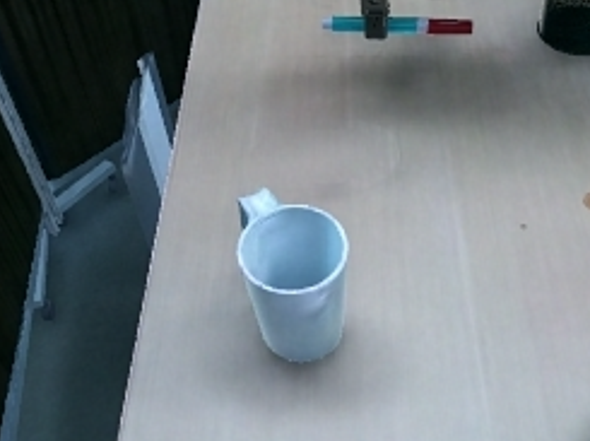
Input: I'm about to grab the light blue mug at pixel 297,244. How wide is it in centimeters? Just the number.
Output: 7.0
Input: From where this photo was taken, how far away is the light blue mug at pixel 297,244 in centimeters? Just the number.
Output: 59.8
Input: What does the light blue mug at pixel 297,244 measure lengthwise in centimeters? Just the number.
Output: 11.9
